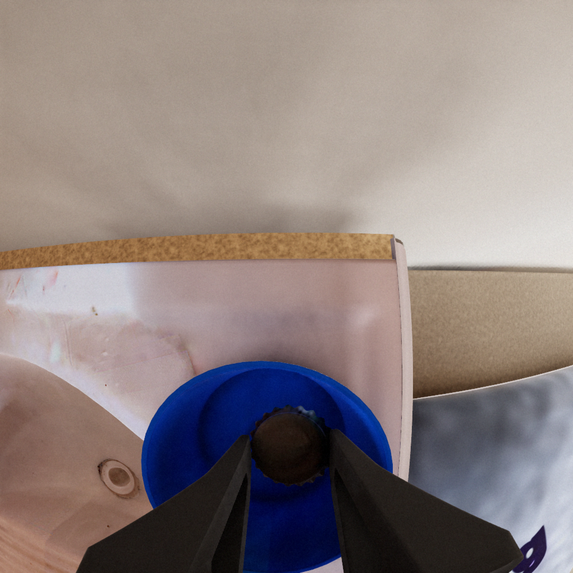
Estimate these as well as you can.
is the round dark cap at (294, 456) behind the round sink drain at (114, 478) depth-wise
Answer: no
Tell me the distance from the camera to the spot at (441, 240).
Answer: around 17.6 centimeters
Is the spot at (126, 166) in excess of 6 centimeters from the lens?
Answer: yes
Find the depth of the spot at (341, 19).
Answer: around 4.3 centimeters
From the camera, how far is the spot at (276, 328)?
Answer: around 16.0 centimeters
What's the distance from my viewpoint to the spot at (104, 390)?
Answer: around 15.4 centimeters
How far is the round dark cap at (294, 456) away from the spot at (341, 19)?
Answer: around 12.7 centimeters
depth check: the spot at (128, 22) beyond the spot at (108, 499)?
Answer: no
